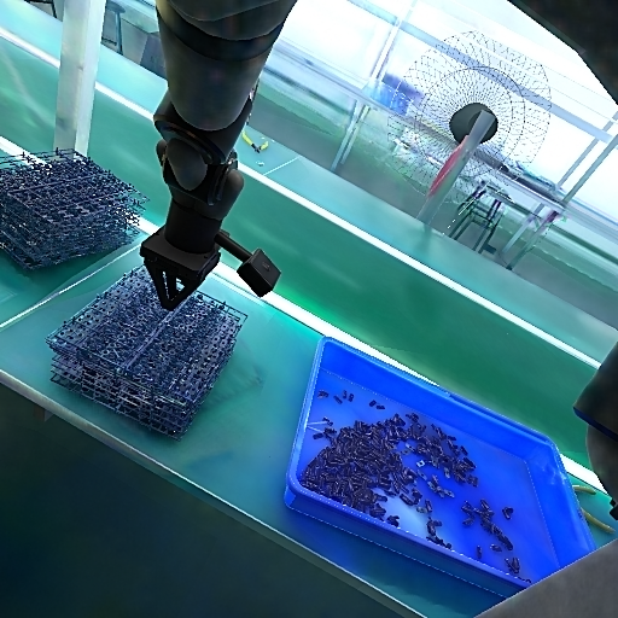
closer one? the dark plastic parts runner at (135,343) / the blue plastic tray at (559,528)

dark plastic parts runner

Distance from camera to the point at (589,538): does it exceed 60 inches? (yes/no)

no

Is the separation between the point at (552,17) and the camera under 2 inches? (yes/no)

no

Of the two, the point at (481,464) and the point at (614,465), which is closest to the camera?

point at (614,465)

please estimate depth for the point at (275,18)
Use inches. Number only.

7.1

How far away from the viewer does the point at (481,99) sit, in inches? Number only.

67.4

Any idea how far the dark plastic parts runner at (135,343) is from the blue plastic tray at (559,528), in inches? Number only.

26.5

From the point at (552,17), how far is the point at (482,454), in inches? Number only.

29.3

